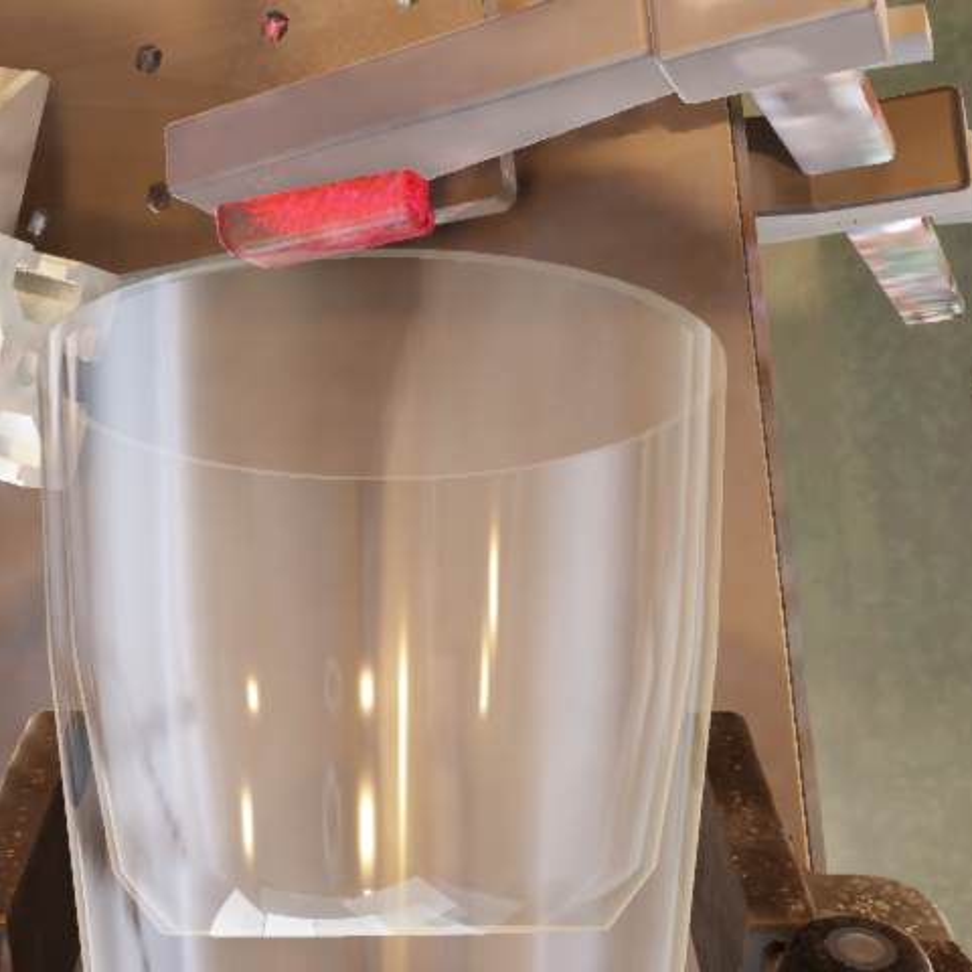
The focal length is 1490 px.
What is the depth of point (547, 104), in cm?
21.4
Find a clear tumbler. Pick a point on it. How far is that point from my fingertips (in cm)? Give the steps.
Where the fingertips would meet: pixel (389, 761), depth ≈ 17.7 cm
Clear tumbler: pixel (280, 482), depth ≈ 13.1 cm
Forward = object depth - fingertip depth = 13.1 - 17.7 = -4.6 cm
Right of the fingertips ≈ -0.9 cm
Down from the fingertips ≈ -3.3 cm
Straight-line distance = √(forward² + right² + down²) = √((-4.6)² + (-0.9)² + (-3.3)²) = 5.7 cm
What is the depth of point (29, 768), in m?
0.15
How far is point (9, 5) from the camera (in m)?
0.28
